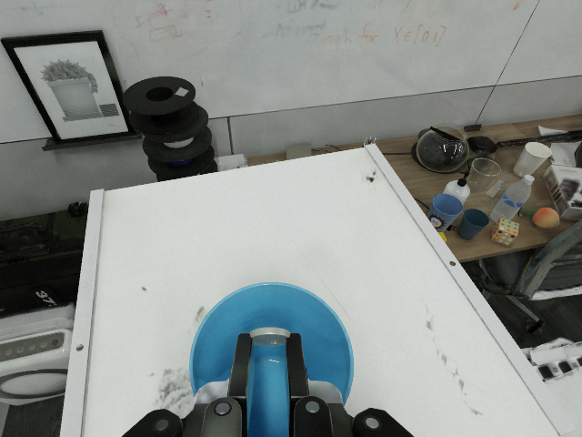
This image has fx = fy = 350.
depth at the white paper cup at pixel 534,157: 131.9 centimetres
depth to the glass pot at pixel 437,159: 132.6 centimetres
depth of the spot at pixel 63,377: 126.7 centimetres
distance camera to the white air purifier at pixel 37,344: 114.4 centimetres
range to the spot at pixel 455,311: 27.6 centimetres
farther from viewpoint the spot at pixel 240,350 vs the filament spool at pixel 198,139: The filament spool at pixel 198,139
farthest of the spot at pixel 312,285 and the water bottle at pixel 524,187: The water bottle at pixel 524,187
